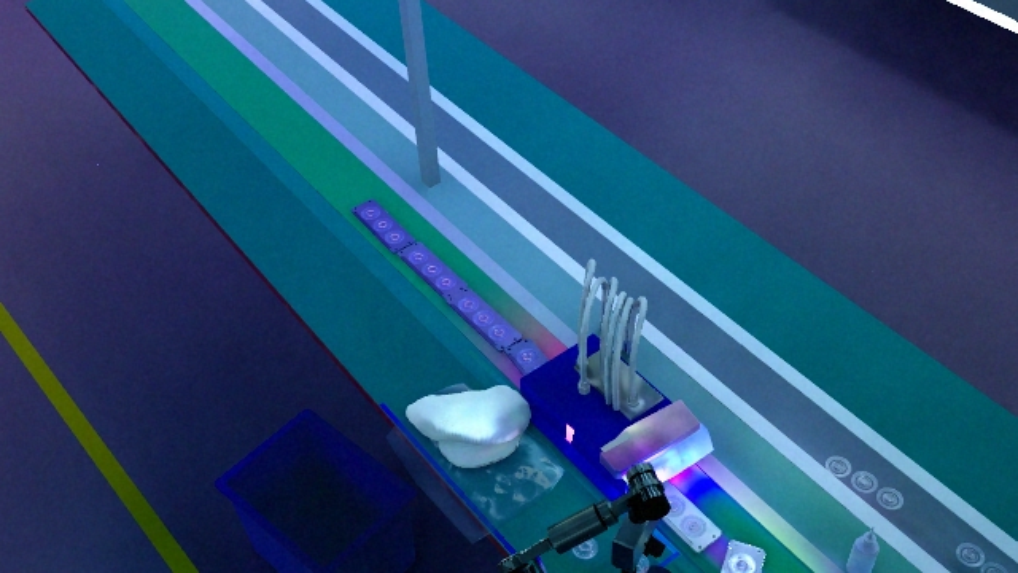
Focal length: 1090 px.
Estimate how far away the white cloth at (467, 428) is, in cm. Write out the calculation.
Actual span ≈ 23.8 cm
Opposite edges: (425, 435), (529, 420)
Apparent span = √((529 - 425)² + (435 - 420)²) = 105 px
Distance from the camera = focal length × actual span / apparent span = 1090 × 23.8 / 105 = 247.1 cm
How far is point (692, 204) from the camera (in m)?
2.992
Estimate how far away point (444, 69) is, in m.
3.506
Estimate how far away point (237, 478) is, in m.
2.952
